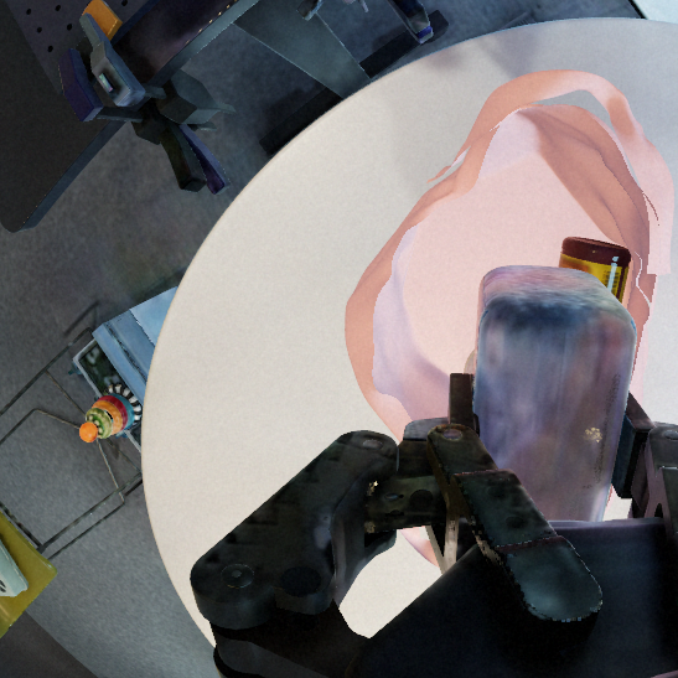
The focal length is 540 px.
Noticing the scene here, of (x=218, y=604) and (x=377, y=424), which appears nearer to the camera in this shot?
(x=218, y=604)

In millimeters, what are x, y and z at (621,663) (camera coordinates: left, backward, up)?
(-36, -57, -45)

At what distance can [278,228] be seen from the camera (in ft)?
1.273

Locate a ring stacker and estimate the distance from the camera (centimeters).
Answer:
(104, 417), 114.6 centimeters

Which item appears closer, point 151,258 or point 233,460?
point 233,460

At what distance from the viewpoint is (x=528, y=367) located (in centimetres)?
12.0

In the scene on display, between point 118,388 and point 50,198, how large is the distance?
0.875 meters

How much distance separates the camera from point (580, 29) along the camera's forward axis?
307mm

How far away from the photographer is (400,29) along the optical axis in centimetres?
124.3

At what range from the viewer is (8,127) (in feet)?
1.350

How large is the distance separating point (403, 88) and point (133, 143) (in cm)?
136.7

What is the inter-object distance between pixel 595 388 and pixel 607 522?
1.53 inches

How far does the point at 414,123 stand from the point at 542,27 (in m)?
0.115

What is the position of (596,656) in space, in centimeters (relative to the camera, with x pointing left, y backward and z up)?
(-3.3, -5.9, -4.4)

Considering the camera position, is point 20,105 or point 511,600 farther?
point 20,105

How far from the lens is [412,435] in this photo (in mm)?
129

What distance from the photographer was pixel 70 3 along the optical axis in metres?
0.355

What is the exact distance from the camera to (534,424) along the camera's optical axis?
0.124 m
